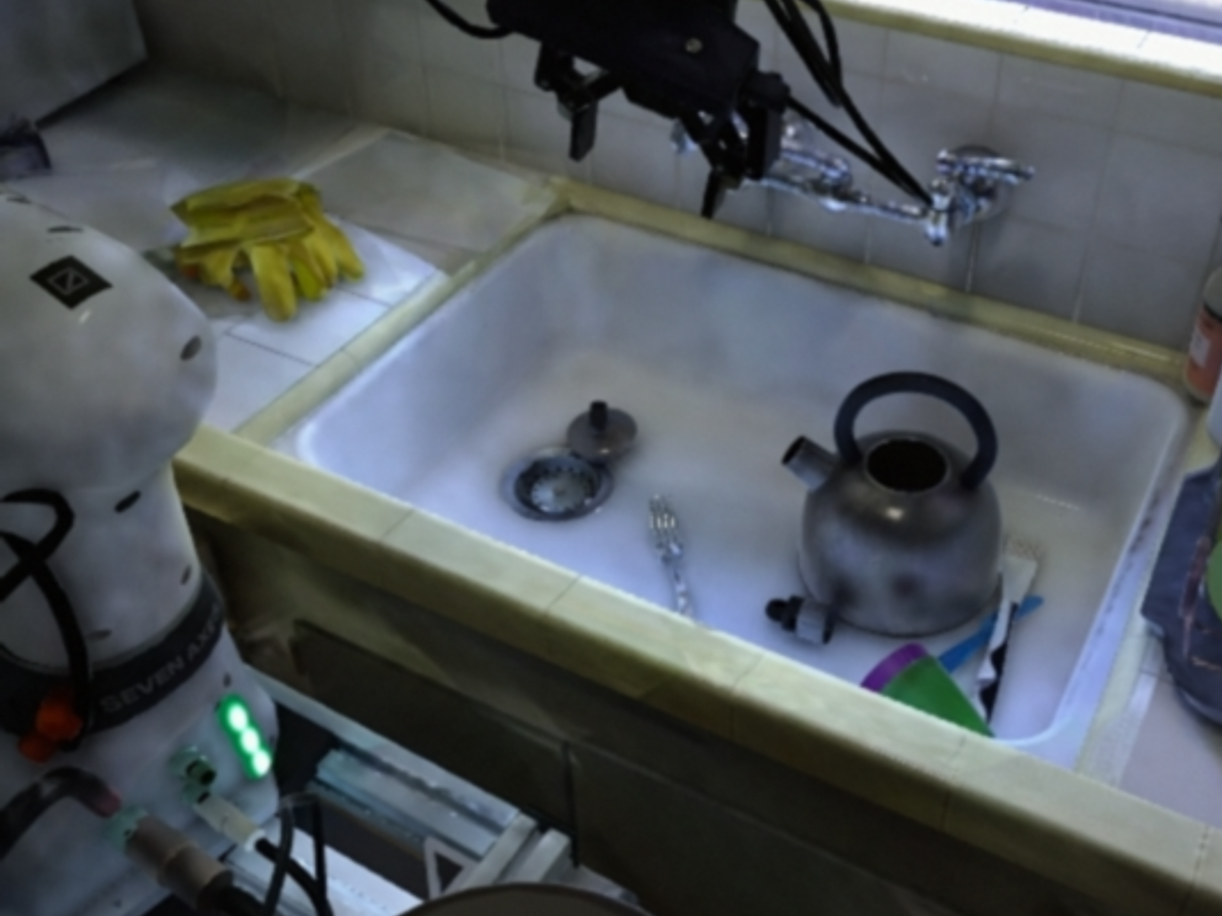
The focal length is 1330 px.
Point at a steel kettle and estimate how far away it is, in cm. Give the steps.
Position in the image: (862, 544)
Endpoints: (884, 374), (901, 639)
Span in the image = √((901 - 884)² + (639 - 374)²) = 266 px
Real span ≈ 24.6 cm
Depth = focal length × real span / span in the image = 1330 × 24.6 / 266 = 123.0 cm
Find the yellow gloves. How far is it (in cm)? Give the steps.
Position in the image: (256, 209)
Endpoints: (201, 278), (321, 212)
Span in the image = √((321 - 201)² + (278 - 212)²) = 137 px
Real span ≈ 13.6 cm
Depth = focal length × real span / span in the image = 1330 × 13.6 / 137 = 132.0 cm
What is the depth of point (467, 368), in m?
1.381
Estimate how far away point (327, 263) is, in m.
1.316
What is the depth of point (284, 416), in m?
1.175
